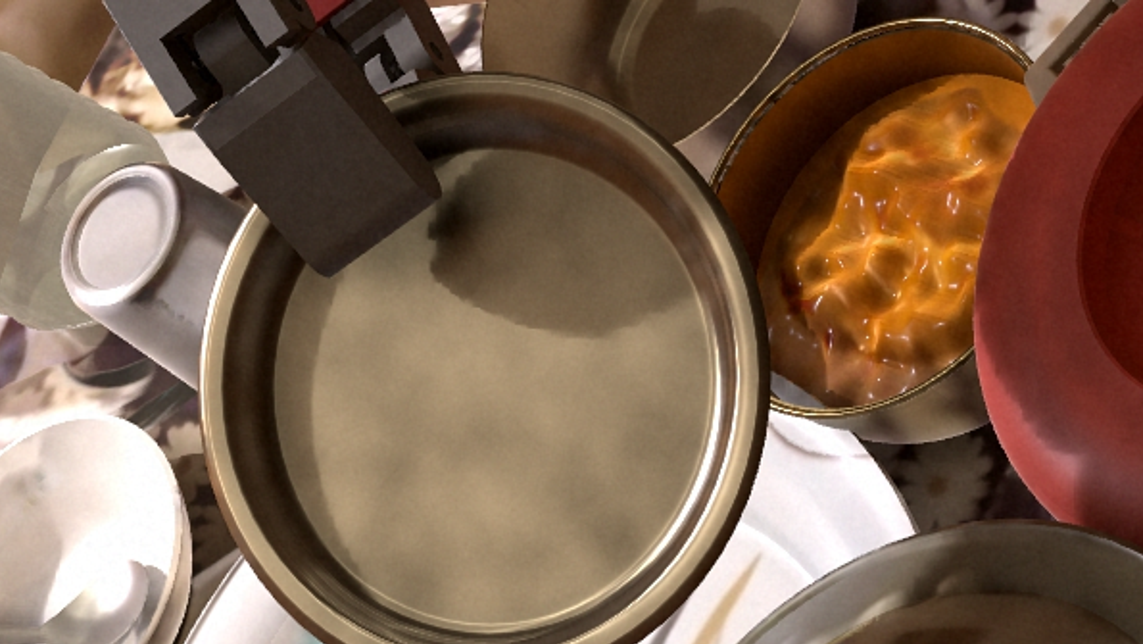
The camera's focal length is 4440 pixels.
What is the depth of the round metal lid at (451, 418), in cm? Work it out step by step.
True span ≈ 15.0 cm
Edge pixels: (261, 583), (714, 192)
Apparent span = √((714 - 261)² + (583 - 192)²) = 598 px
Depth = focal length · true span / apparent span = 4440 · 15.0 / 598 = 111.4 cm
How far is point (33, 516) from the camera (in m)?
1.452
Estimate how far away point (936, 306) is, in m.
1.245
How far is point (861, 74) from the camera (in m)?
1.283
